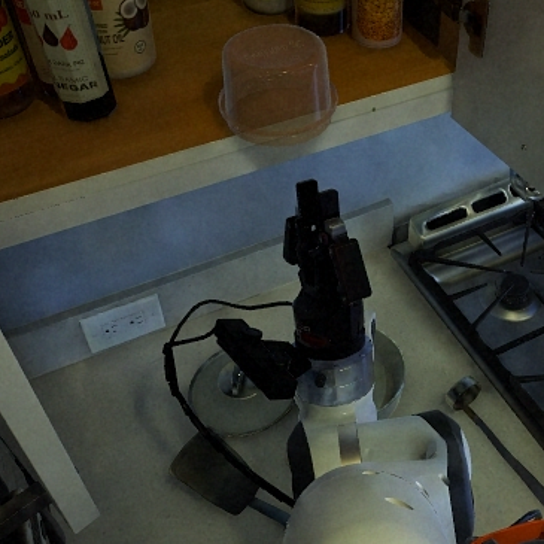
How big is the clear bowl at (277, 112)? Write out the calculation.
Physical size ≈ 12.0 cm
Edge pixels: (277, 24), (277, 146)
Apparent size = 146 - 24 = 122 px
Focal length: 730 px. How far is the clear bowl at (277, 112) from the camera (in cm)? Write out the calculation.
Distance from the camera = focal length · physical size / apparent size = 730 · 12.0 / 122 = 71.8 cm
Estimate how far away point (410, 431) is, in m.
0.73
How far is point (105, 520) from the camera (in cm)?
100.4
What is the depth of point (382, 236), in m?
1.37
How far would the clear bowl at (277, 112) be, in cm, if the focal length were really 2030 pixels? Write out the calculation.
Distance from the camera = focal length · physical size / apparent size = 2030 · 12.0 / 122 = 199.7 cm
